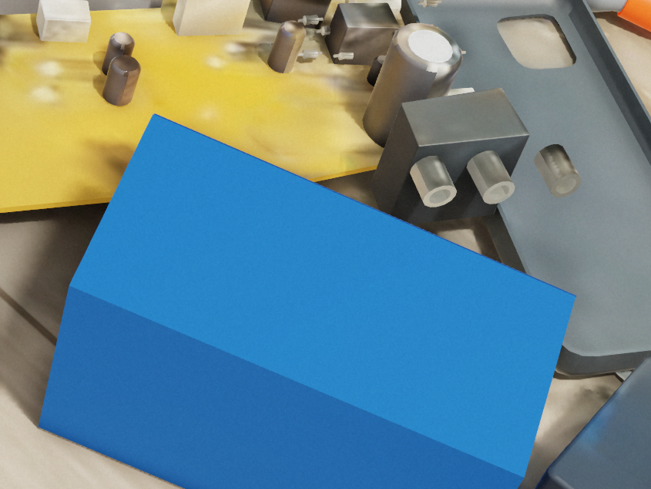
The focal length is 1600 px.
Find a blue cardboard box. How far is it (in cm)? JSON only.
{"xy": [407, 369], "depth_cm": 30.0}
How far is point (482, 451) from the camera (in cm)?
29.2
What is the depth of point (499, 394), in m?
0.30
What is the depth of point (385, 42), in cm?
40.6
